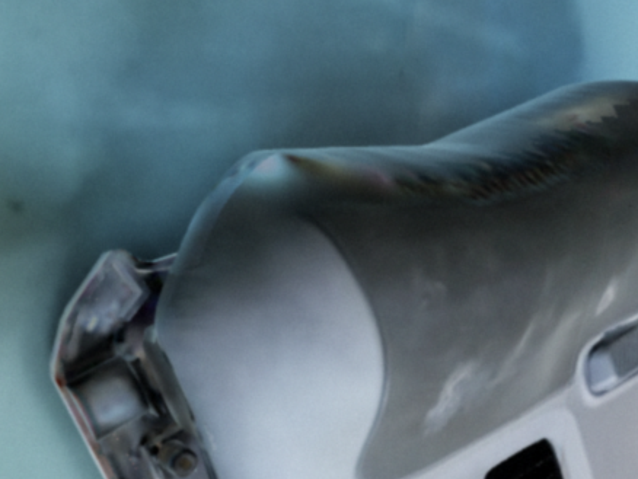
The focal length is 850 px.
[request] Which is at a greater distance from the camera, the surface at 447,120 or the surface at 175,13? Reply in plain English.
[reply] Looks like the surface at 447,120.
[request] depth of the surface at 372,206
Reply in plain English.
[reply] About 117mm from the camera.
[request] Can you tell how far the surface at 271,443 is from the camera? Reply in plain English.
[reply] About 125mm from the camera.
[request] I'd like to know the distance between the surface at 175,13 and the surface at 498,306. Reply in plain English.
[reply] ~85mm
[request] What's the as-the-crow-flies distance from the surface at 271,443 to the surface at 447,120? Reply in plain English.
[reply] Looks like 95mm.
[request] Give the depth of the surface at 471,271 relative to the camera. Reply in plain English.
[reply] 118mm from the camera.
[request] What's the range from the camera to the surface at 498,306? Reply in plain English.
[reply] Approximately 122mm.
